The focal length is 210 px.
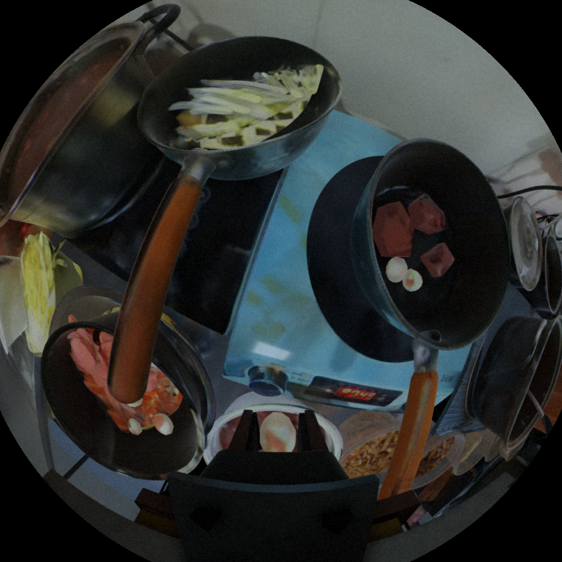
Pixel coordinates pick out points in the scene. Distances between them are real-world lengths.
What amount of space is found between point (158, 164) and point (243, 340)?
23.0cm

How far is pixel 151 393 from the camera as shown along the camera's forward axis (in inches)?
7.14

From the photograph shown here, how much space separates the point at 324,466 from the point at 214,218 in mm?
217

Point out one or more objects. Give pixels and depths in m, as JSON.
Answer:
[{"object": "small egg", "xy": [281, 426], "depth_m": 0.089}, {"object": "cabbage", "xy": [250, 105], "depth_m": 0.167}]

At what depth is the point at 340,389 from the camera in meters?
0.218

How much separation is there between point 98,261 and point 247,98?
0.256m

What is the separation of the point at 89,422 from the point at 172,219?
10.85 inches

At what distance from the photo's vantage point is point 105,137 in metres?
0.118

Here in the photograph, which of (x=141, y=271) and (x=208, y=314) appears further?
(x=208, y=314)

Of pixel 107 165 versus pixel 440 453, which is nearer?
pixel 107 165

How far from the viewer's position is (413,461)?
10.2 centimetres

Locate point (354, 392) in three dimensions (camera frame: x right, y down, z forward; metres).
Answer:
(0.088, 0.134, 0.220)

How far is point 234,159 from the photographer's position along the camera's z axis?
13.8cm

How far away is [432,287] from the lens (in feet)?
0.676

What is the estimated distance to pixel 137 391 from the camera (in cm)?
8.9

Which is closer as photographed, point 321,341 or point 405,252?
point 405,252

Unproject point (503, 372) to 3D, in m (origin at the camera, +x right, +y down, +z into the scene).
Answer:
(0.323, 0.132, 0.165)

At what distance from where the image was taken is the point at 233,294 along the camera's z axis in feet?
0.673
